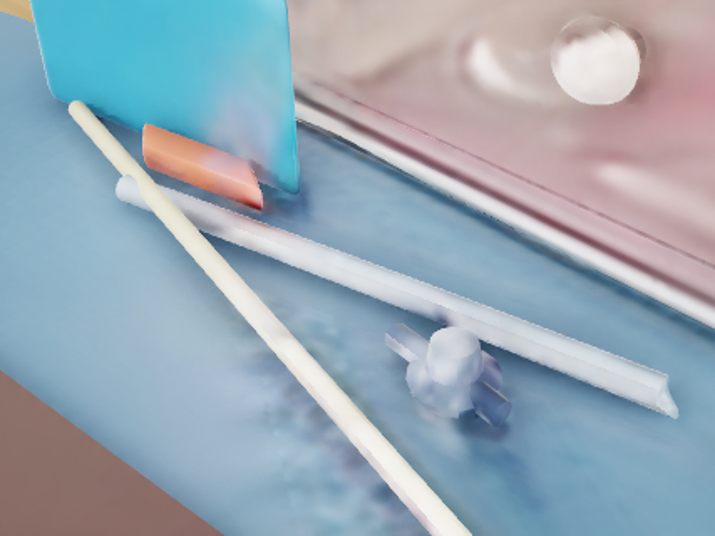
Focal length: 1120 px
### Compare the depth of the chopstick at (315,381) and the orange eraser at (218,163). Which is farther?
The orange eraser

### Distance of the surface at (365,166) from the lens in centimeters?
32.0 cm

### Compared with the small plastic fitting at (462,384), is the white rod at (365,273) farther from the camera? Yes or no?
Yes

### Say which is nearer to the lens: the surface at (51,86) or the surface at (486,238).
The surface at (486,238)

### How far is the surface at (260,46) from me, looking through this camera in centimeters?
28.0 cm

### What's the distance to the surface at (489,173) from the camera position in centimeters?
29.2 cm

